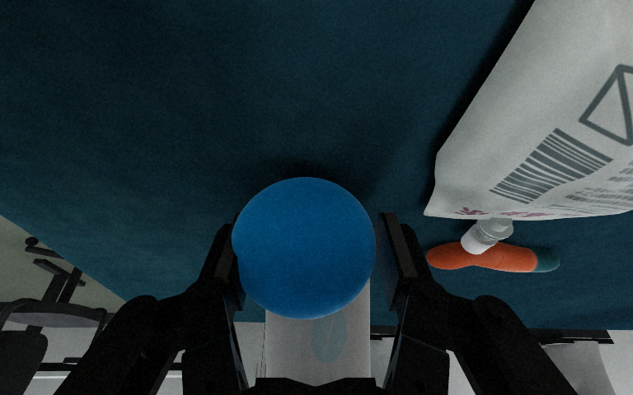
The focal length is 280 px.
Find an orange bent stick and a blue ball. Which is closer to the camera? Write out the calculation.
Orange bent stick: at (532, 257), depth ≈ 19.6 cm
Blue ball: at (316, 263), depth ≈ 9.2 cm
Depths: 9.2 < 19.6
Closer to the camera: blue ball
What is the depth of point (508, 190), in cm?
10.6
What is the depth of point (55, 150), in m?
0.115
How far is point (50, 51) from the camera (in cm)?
8.1
